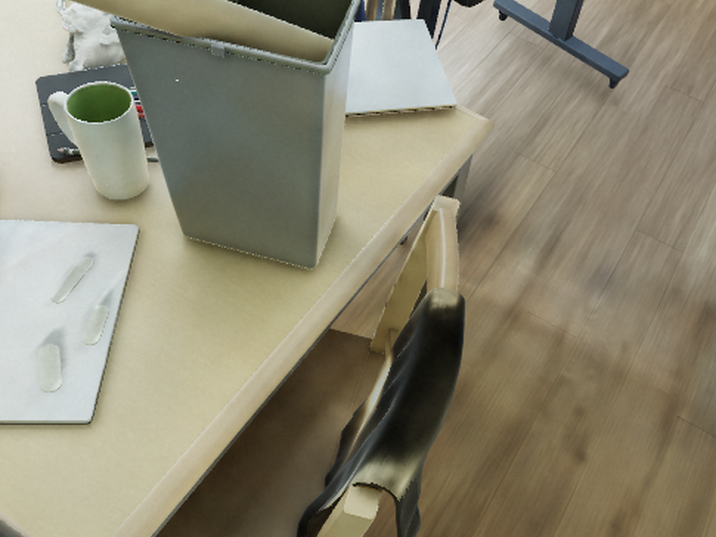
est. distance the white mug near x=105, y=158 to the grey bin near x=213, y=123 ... 9.6 inches
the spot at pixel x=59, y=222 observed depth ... 41.3 inches
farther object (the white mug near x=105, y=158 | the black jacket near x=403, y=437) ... The white mug
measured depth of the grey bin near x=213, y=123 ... 32.6 inches
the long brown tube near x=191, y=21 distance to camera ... 28.4 inches
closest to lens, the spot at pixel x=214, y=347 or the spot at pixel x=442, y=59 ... The spot at pixel x=214, y=347
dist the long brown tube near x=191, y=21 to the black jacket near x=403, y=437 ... 18.3 inches
